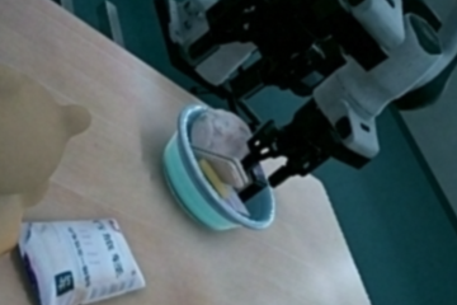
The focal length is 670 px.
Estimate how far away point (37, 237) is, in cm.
72.3
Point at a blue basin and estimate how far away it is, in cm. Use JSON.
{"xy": [201, 210], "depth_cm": 100.9}
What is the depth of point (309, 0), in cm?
64.6
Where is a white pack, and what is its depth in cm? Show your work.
Pixel: (64, 282)
Endpoints: (65, 221), (94, 301)
Size in pixels = √((94 - 65)² + (301 - 221)²) = 85 px
Physical size ≈ 9.6 cm
Depth = focal length · physical size / size in pixels = 670 · 9.6 / 85 = 75.7 cm
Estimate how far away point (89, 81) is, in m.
1.034
